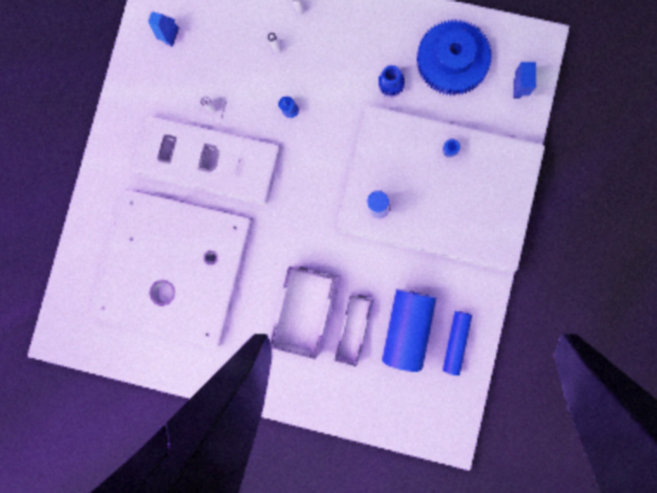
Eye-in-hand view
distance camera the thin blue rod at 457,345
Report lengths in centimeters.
roughly 29.8 cm
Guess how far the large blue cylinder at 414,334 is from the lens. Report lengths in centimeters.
roughly 28.7 cm
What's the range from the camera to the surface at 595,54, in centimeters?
roughly 30.4 cm
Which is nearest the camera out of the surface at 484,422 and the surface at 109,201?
the surface at 484,422
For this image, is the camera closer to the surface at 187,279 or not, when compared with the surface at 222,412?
no
